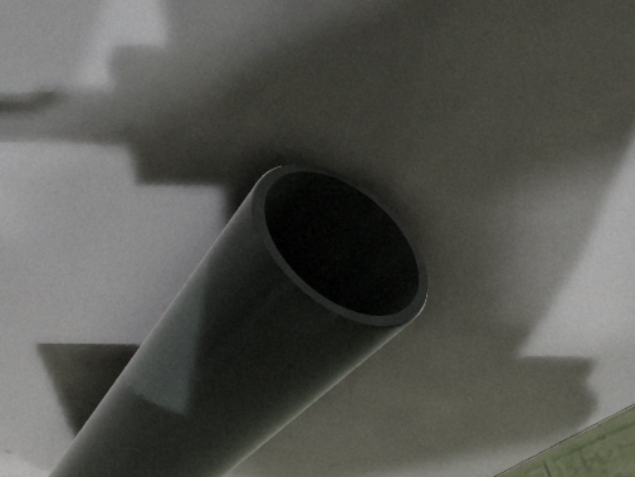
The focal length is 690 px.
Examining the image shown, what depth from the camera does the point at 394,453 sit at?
0.547 ft

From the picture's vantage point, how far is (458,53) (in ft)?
0.290

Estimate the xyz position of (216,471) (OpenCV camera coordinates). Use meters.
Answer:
(-0.017, 0.038, 0.110)

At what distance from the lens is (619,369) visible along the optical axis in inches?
5.68

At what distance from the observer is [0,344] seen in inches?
4.86

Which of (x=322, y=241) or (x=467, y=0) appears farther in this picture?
(x=322, y=241)

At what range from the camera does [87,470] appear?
0.397ft

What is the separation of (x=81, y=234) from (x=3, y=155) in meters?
0.018

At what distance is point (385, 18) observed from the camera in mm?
84

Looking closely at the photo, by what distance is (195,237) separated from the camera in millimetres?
107

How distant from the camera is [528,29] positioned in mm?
87

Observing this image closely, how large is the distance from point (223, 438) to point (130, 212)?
0.037 metres

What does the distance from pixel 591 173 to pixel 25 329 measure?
0.314ft

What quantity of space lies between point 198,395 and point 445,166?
0.154 feet

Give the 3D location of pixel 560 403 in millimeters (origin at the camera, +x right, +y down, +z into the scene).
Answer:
(49, 35, 153)

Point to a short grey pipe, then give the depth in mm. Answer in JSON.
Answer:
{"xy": [299, 330], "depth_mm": 83}
